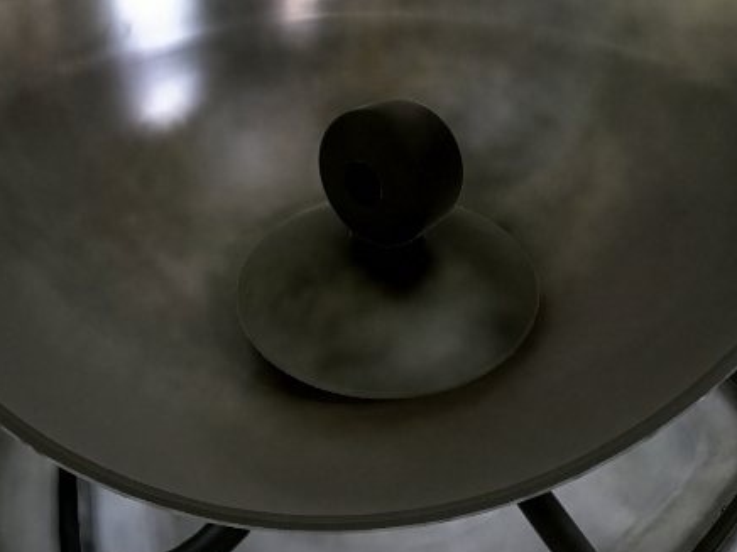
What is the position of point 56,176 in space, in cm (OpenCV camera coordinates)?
(-7.8, -2.3, 7.3)

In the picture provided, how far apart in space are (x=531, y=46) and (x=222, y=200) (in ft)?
0.384

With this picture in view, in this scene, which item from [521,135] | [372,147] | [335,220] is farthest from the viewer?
[521,135]

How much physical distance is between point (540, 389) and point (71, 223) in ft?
0.351

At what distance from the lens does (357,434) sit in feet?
0.203

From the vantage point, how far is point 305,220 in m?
0.104

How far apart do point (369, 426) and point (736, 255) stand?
6.6 cm

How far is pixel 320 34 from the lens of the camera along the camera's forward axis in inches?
5.08

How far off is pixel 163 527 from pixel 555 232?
0.498 ft

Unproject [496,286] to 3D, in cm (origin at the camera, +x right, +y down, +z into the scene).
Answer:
(2.8, 0.2, 8.1)

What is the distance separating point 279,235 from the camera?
10.1cm

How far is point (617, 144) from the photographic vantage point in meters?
0.089

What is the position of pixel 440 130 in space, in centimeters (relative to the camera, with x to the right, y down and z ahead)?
(1.3, -2.8, 7.0)

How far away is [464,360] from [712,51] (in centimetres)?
8.9

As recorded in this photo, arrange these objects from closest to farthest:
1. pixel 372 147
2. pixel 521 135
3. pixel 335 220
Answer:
pixel 372 147 → pixel 335 220 → pixel 521 135

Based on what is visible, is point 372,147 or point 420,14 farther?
point 420,14

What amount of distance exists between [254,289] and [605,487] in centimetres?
12.2

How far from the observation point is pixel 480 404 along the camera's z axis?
64 mm

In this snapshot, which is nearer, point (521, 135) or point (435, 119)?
point (435, 119)

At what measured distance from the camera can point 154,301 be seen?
8.6 centimetres

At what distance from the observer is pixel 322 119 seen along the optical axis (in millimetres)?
141

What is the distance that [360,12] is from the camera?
12.5 centimetres
